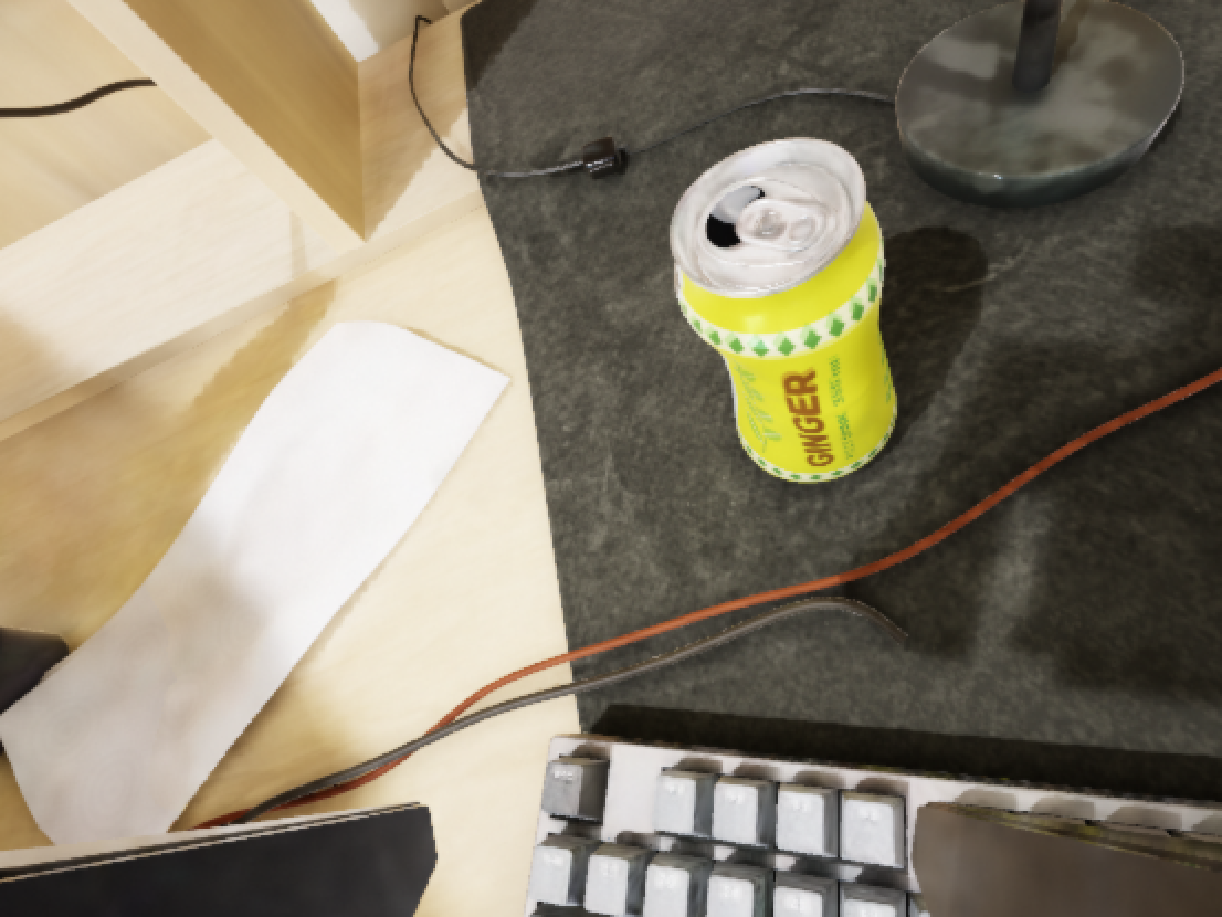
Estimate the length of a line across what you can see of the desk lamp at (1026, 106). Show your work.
Actual size ≈ 12.1 cm
Edge pixels: (941, 192), (1128, 6)
Apparent size = √((1128 - 941)² + (192 - 6)²) = 264 px
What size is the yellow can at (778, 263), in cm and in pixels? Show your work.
Actual size ≈ 11.6 cm
Edge pixels: (766, 143), (801, 481)
Apparent size = √((801 - 766)² + (481 - 143)²) = 340 px
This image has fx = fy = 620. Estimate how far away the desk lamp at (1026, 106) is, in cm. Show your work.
Distance = focal length × actual size / apparent size = 620 × 12.1 / 264 = 28.4 cm
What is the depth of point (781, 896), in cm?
17.2
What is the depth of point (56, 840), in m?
0.287
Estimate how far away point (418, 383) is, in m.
0.344
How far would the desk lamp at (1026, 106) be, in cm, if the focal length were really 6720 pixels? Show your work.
Distance = focal length × actual size / apparent size = 6720 × 12.1 / 264 = 308.0 cm
